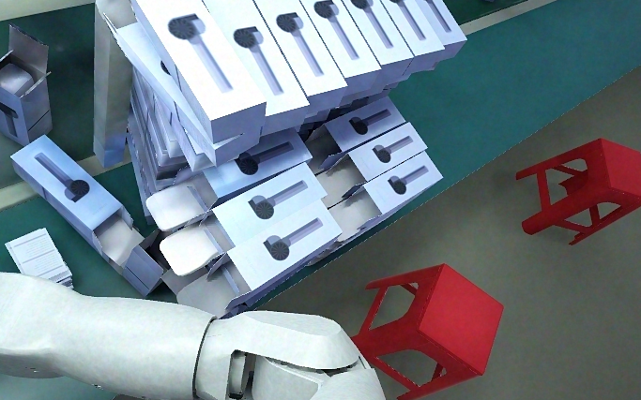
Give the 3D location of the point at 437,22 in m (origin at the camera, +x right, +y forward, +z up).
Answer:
(0.211, 0.899, 0.319)

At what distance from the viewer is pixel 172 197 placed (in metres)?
0.785

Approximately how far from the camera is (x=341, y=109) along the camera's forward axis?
1.043 m

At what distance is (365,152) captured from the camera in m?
0.970

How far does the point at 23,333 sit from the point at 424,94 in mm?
1219

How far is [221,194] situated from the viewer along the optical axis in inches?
29.43

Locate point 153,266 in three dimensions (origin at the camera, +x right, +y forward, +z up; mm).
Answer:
(-262, 783, -104)

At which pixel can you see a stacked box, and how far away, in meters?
(398, 187), 0.967 meters

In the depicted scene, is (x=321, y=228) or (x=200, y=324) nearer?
(x=200, y=324)

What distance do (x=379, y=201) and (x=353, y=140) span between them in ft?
0.431

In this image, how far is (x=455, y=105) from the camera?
1505 mm

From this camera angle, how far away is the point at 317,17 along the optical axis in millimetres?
706

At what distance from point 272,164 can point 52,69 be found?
59.1 cm

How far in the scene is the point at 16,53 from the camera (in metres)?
0.842

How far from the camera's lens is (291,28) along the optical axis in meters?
0.678

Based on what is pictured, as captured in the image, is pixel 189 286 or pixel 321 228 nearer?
pixel 189 286

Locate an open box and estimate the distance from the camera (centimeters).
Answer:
(25, 125), 89.3 centimeters

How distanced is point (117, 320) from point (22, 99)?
504 millimetres

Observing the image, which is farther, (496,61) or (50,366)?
(496,61)
